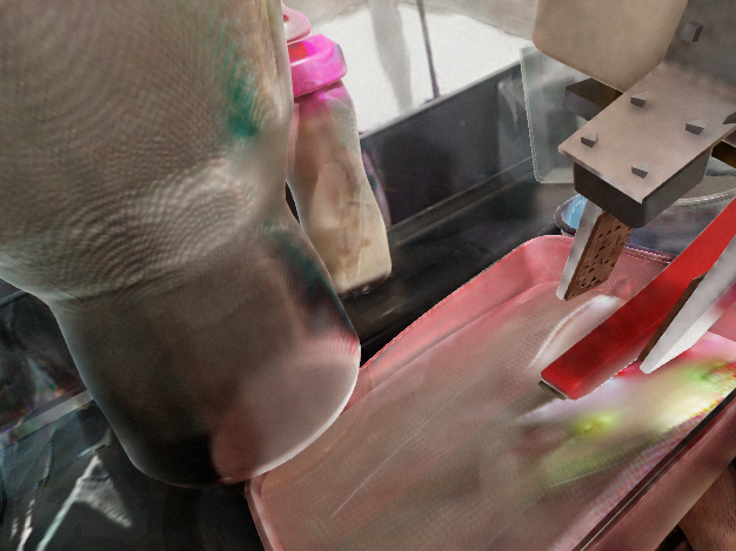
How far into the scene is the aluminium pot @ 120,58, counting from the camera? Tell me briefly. Depth: 4.9 inches.
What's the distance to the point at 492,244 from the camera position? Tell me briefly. Looks like 13.8 inches.
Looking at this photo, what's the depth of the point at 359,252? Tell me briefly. Depth: 12.6 inches.
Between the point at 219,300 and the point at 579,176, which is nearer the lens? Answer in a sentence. Pretty sure it's the point at 579,176.
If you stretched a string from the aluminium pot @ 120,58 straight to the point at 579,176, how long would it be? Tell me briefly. About 4.9 inches.
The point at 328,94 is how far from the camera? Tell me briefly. Estimated at 11.0 inches.
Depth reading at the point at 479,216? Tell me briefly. Depth: 15.7 inches.
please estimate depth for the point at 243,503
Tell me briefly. Estimated at 10.0 inches.
